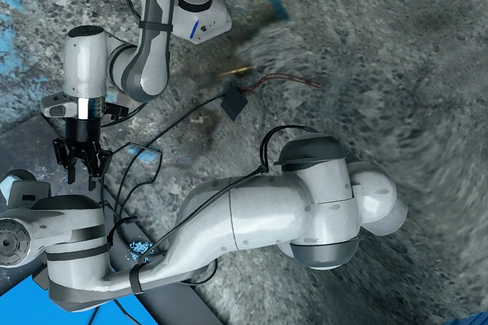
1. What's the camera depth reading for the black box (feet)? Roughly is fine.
5 feet.
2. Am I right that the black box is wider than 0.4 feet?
No.
